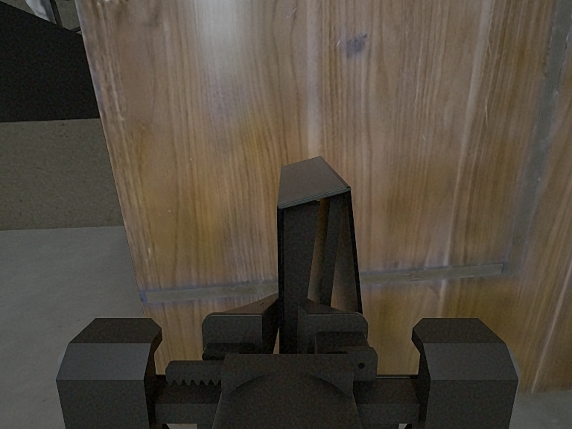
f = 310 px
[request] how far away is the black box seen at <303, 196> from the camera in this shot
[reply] 14.9 centimeters, roughly.
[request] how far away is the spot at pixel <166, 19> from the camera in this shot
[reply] 29.1 centimeters, roughly.
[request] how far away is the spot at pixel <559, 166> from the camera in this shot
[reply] 36.4 centimeters, roughly.
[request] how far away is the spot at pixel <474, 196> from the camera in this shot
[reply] 36.9 centimeters, roughly.
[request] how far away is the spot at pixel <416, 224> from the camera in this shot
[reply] 37.6 centimeters, roughly.
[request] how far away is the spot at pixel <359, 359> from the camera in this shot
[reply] 12.9 centimeters, roughly.
